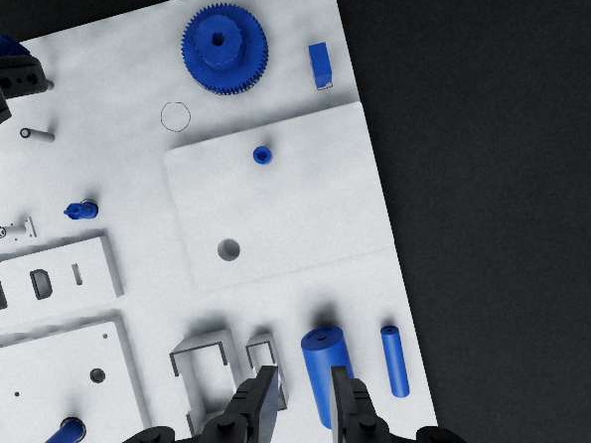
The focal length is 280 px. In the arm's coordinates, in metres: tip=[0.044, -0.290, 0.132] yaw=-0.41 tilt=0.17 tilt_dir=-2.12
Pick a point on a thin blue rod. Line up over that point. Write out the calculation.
Thin blue rod: at (395, 346)
Where the gripper would land: (313, 299)
Offset right in the image ≈ 0.062 m
Offset up in the image ≈ -0.030 m
Image right, in the arm's axes = (cos(yaw), sin(yaw)) = (cos(-0.41), sin(-0.41)) = (0.917, -0.399)
Image up, in the arm's axes = (-sin(yaw), cos(yaw)) = (0.399, 0.917)
Move = offset right * image right + offset up * image up = 0.062 * (0.917, -0.399) + (-0.030) * (0.399, 0.917) = (0.045, -0.052) m
Target = tip + move = (0.044, -0.290) + (0.045, -0.052) = (0.089, -0.342) m
Distance to move = sqrt(0.045^2 + (-0.052)^2) = 0.069 m
Lined up to begin with (within 0.02 m)? 0.069 >= 0.02, so no
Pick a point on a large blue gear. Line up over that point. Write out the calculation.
Large blue gear: at (226, 67)
Where the gripper would land: (313, 299)
Offset right in the image ≈ -0.060 m
Offset up in the image ≈ 0.173 m
Image right, in the arm's axes = (cos(yaw), sin(yaw)) = (cos(-0.41), sin(-0.41)) = (0.917, -0.399)
Image up, in the arm's axes = (-sin(yaw), cos(yaw)) = (0.399, 0.917)
Move = offset right * image right + offset up * image up = -0.060 * (0.917, -0.399) + 0.173 * (0.399, 0.917) = (0.014, 0.183) m
Target = tip + move = (0.044, -0.290) + (0.014, 0.183) = (0.058, -0.107) m
Distance to move = sqrt(0.014^2 + 0.183^2) = 0.184 m
Lined up to begin with (within 0.02 m)? 0.184 >= 0.02, so no
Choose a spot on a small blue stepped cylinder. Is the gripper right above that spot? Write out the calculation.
Small blue stepped cylinder: at (90, 208)
Where the gripper would land: (313, 299)
Offset right in the image ≈ -0.171 m
Offset up in the image ≈ 0.073 m
Image right, in the arm's axes = (cos(yaw), sin(yaw)) = (cos(-0.41), sin(-0.41)) = (0.917, -0.399)
Image up, in the arm's axes = (-sin(yaw), cos(yaw)) = (0.399, 0.917)
Move = offset right * image right + offset up * image up = -0.171 * (0.917, -0.399) + 0.073 * (0.399, 0.917) = (-0.128, 0.135) m
Target = tip + move = (0.044, -0.290) + (-0.128, 0.135) = (-0.084, -0.155) m
Distance to move = sqrt((-0.128)^2 + 0.135^2) = 0.186 m
Lined up (within 0.02 m)? 0.186 >= 0.02, so no
